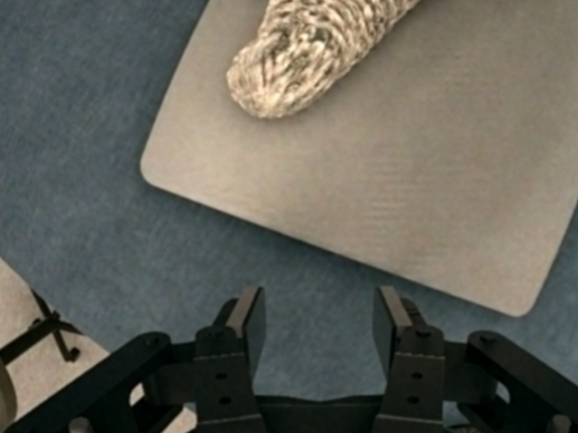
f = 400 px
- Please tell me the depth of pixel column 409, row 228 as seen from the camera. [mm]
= 181
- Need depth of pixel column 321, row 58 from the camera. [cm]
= 15.0
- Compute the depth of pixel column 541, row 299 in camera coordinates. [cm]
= 19.7
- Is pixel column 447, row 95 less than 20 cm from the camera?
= yes
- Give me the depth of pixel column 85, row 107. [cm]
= 19.8
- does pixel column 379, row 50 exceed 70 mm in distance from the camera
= yes
